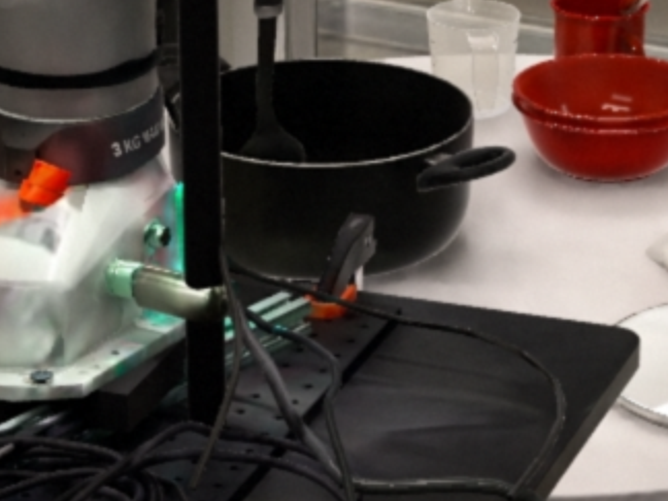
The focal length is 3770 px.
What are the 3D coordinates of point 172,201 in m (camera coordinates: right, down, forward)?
(-0.100, -0.031, 2.336)

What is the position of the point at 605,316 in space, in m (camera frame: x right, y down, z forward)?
(0.207, 0.050, 2.886)

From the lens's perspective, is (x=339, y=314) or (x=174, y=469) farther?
(x=339, y=314)

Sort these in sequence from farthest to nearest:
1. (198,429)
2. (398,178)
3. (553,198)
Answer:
1. (553,198)
2. (398,178)
3. (198,429)

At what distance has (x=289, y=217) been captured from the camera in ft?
9.545

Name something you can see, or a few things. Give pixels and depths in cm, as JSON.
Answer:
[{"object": "red bowl", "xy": [625, 157], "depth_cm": 310.9}]

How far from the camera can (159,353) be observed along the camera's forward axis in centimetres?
230.9

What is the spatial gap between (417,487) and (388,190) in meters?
0.708

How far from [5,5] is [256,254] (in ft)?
2.284

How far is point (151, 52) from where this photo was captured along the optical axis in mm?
2308

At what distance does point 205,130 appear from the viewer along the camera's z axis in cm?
222.3

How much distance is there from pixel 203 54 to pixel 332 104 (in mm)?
924

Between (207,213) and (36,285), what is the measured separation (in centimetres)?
11.1

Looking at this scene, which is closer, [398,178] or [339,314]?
[339,314]

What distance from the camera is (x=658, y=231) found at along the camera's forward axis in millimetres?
3043

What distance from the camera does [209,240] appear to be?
7.382 ft

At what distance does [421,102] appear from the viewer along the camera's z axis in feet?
10.137

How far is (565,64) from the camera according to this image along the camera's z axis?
126.85 inches
